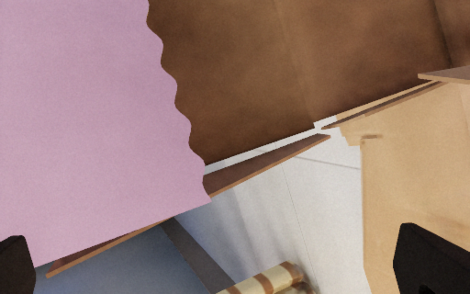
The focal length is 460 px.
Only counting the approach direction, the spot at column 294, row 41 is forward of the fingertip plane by 0.192m.
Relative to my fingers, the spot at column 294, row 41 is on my right.
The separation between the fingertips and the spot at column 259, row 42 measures 0.193m.
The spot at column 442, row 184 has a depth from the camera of 0.354m.
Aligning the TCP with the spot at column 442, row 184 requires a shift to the right.
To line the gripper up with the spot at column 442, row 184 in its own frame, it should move 0.171m right and 0.121m down.
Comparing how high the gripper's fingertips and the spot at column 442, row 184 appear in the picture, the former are lower.
